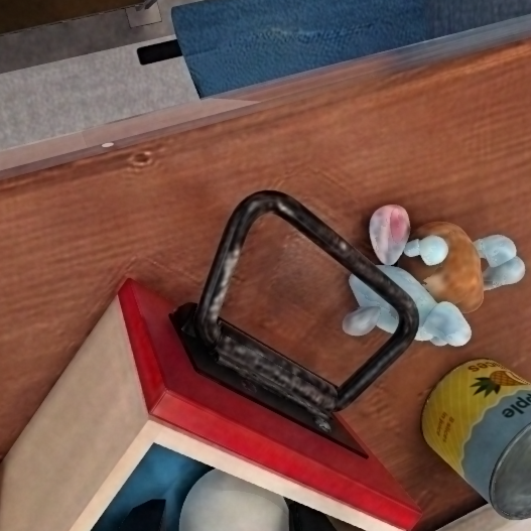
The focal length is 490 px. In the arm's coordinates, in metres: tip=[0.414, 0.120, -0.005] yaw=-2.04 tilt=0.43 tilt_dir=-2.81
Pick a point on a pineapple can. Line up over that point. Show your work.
Pineapple can: pixel (476, 423)
Spot straight below the gripper: (213, 491)
Error right in the picture ~ 0.140 m
Error up in the picture ~ -0.005 m (measured in the arm's xy plane; from this camera angle, the point appears above the landing spot)
Picture right, in the arm's axes = (cos(yaw), sin(yaw)) = (cos(-2.04), sin(-2.04)) = (-0.452, -0.892)
Picture up, in the arm's axes = (-sin(yaw), cos(yaw)) = (0.892, -0.452)
Move = error right * picture right + error up * picture up = 0.140 * (-0.452, -0.892) + (-0.005) * (0.892, -0.452) = (-0.068, -0.123) m
New position = tip + move = (0.414, 0.120) + (-0.068, -0.123) = (0.346, -0.003) m
Length of the move = sqrt((-0.068)**2 + (-0.123)**2) = 0.141 m
Lined up before moving (within 0.02 m)? 0.141 >= 0.02, so no
